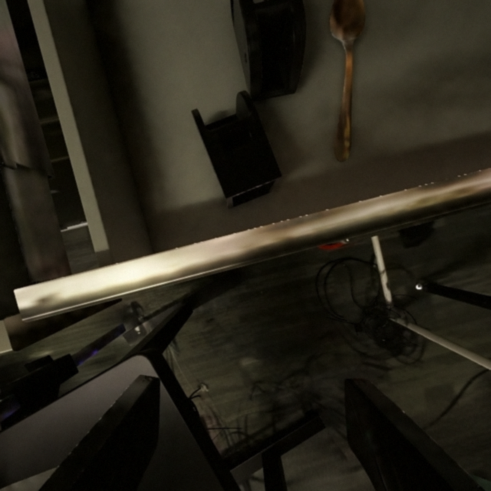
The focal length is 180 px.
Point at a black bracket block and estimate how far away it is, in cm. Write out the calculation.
Location: (248, 140)
Edges: (226, 117), (257, 197)
Apparent size = √((257 - 226)² + (197 - 117)²) = 86 px
Actual size ≈ 8.1 cm
Depth = focal length × actual size / apparent size = 180 × 8.1 / 86 = 17.0 cm
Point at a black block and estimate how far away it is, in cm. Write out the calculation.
Location: (281, 32)
Edges: (238, 51), (305, 46)
Apparent size = √((305 - 238)² + (51 - 46)²) = 67 px
Actual size ≈ 5.9 cm
Depth = focal length × actual size / apparent size = 180 × 5.9 / 67 = 15.9 cm
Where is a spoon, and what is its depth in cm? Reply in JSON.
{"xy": [353, 24], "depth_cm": 17.1}
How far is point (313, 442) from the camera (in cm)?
98.3
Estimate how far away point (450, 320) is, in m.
0.994
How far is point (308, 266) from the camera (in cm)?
97.0
